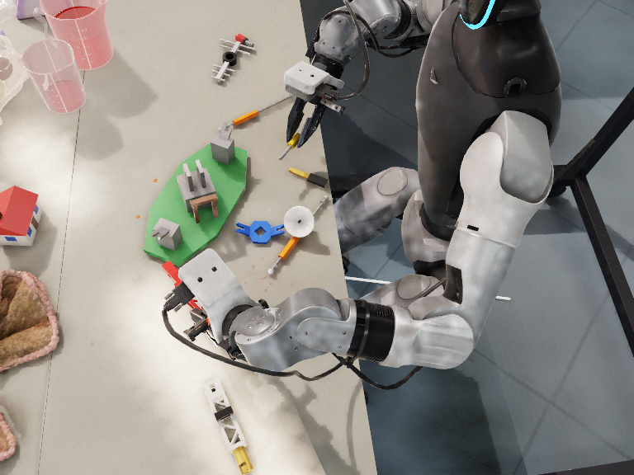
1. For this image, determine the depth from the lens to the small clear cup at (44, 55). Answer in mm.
897 millimetres
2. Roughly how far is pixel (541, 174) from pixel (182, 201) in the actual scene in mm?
517 millimetres
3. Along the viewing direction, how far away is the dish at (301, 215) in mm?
828 millimetres
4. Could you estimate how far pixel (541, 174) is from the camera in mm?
572 millimetres
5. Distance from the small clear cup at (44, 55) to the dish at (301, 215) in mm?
497 millimetres
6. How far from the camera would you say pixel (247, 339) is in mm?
556 millimetres
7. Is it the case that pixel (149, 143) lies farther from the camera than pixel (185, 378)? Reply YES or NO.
YES
